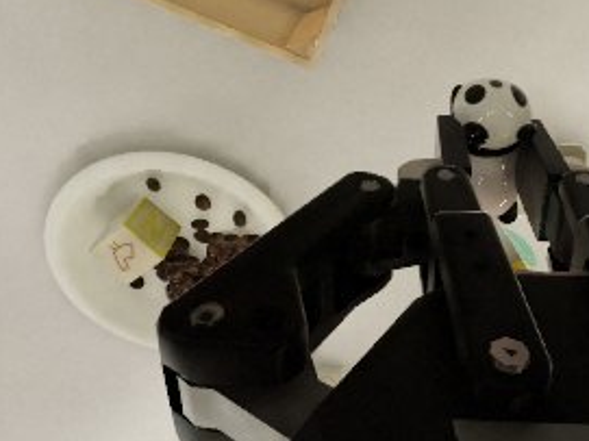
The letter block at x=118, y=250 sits 33.4 cm from the camera.
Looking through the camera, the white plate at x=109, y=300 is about 38.8 cm away.
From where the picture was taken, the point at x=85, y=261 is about 37.5 cm away.
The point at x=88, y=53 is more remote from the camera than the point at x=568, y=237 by 17.7 cm.
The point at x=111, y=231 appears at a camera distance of 33.2 cm.
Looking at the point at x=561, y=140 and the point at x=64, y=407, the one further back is the point at x=64, y=407.
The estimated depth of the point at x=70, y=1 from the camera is 28.2 cm.
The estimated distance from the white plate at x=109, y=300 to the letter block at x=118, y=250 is 6.5 cm.
